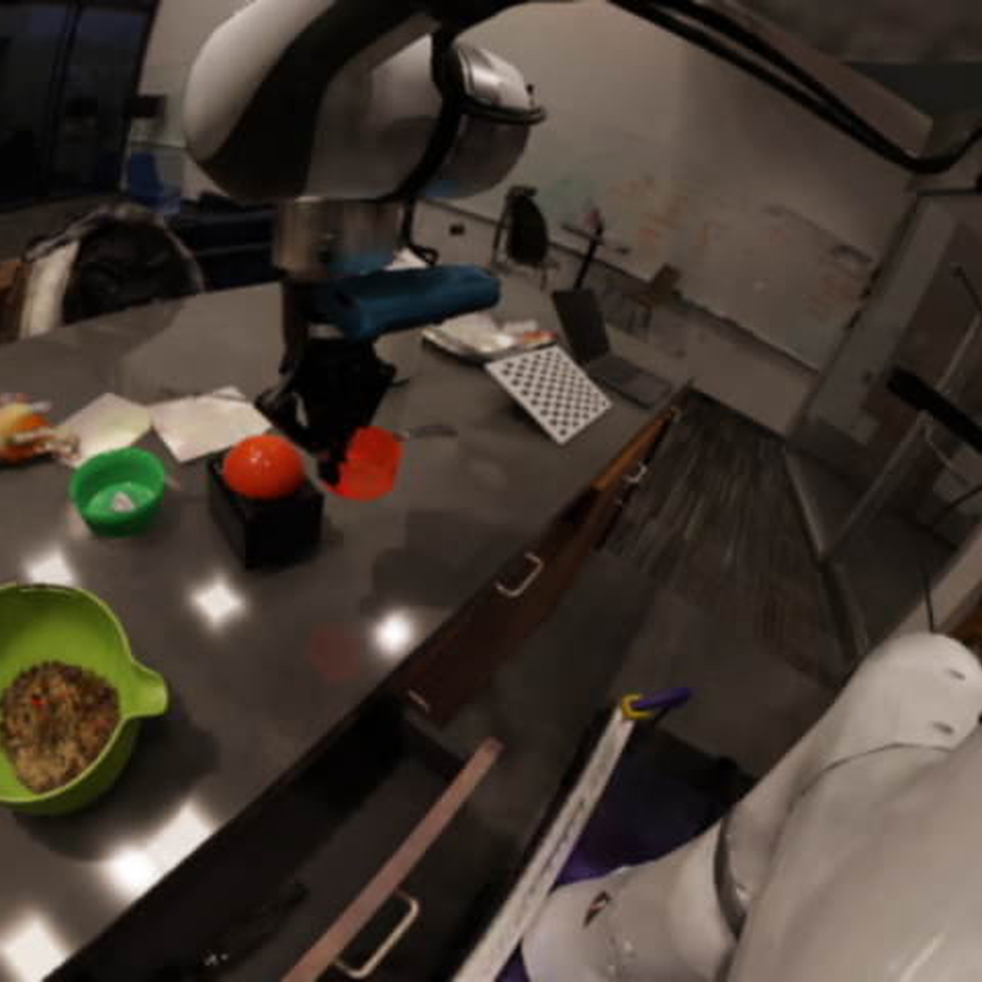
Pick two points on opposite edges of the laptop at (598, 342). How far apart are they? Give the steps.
True size ≈ 38.6 cm
Edges: (554, 290), (651, 405)
Apparent size = √((651 − 554)² + (405 − 290)²) = 150 px
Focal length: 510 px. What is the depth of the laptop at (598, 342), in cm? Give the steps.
Distance = focal length × true size ÷ apparent size = 510 × 38.6 ÷ 150 = 131.2 cm
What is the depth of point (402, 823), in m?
0.445
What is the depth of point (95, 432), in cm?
53.0
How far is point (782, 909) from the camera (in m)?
0.115
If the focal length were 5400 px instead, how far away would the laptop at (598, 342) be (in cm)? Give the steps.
Distance = focal length × true size ÷ apparent size = 5400 × 38.6 ÷ 150 = 1389.6 cm
